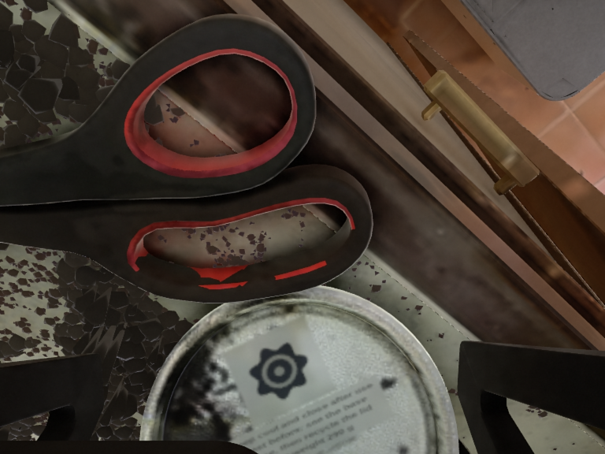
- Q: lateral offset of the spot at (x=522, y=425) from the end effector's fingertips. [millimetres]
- Right 91 mm
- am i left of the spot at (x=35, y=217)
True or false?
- False
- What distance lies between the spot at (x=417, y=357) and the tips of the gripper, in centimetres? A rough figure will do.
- 4 cm
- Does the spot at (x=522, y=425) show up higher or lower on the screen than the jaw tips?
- Lower
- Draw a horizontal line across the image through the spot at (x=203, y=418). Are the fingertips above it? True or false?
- True
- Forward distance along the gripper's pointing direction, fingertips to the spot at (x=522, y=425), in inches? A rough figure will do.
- 2 in
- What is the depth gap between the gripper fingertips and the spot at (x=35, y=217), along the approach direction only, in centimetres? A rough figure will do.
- 1 cm
